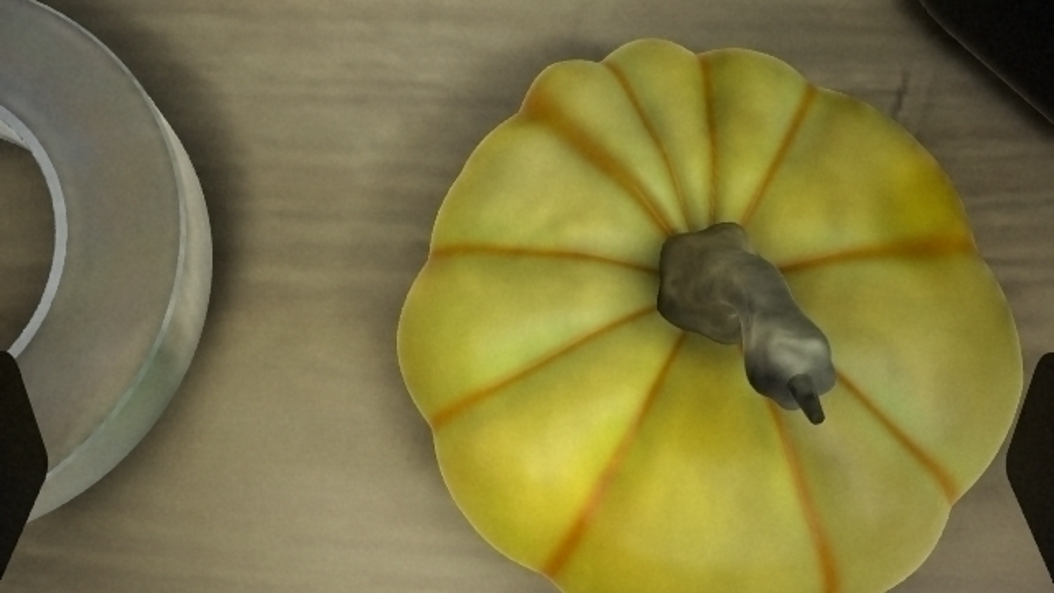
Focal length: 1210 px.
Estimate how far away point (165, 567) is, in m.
0.287
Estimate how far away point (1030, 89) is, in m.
0.304
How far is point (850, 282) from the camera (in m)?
0.239
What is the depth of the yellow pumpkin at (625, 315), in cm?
24.5
